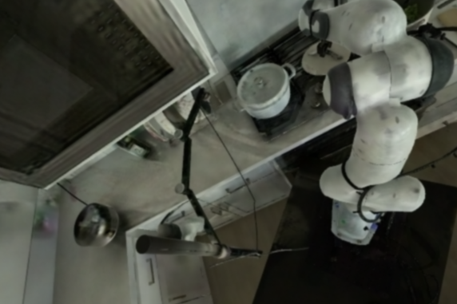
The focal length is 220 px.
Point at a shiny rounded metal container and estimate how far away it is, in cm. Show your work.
Location: (91, 228)
Edges: (74, 225), (119, 225)
Span in the image = 119 - 74 = 45 px
Real span ≈ 25.1 cm
Distance from the camera = focal length * real span / span in the image = 220 * 25.1 / 45 = 122.7 cm
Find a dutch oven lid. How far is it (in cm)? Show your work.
Location: (260, 87)
Edges: (242, 106), (282, 67)
Span in the image = sqrt((282 - 242)^2 + (106 - 67)^2) = 56 px
Real span ≈ 23.6 cm
Distance from the camera = focal length * real span / span in the image = 220 * 23.6 / 56 = 92.7 cm
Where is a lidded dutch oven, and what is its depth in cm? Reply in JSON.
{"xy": [268, 112], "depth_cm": 98.1}
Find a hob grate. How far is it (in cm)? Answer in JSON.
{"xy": [272, 45], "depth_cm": 118.5}
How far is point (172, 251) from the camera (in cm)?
47.8
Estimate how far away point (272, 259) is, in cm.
105.6
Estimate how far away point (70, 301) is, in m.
1.301
